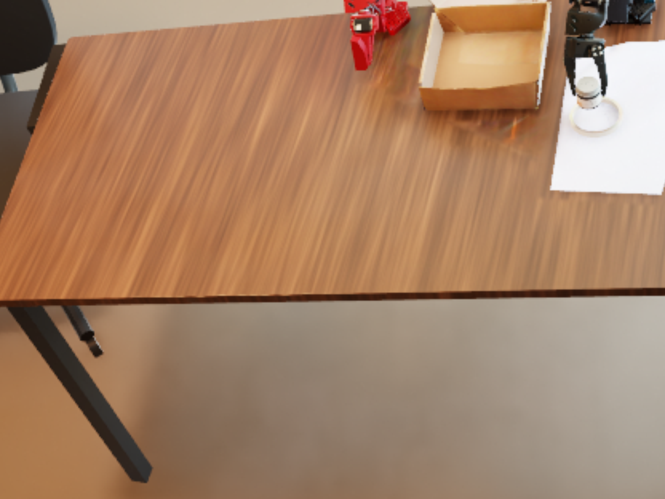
Compute the depth of the cardboard box at [493, 51] in camera coordinates. Approximately 2.33 metres
What's the straight distance from the surface at [579, 242] over to the white paper sheet at [641, 98]? Approximately 0.34 metres
Where along the depth axis is the white paper sheet at [641, 98], counting from the camera? Approximately 2.17 metres
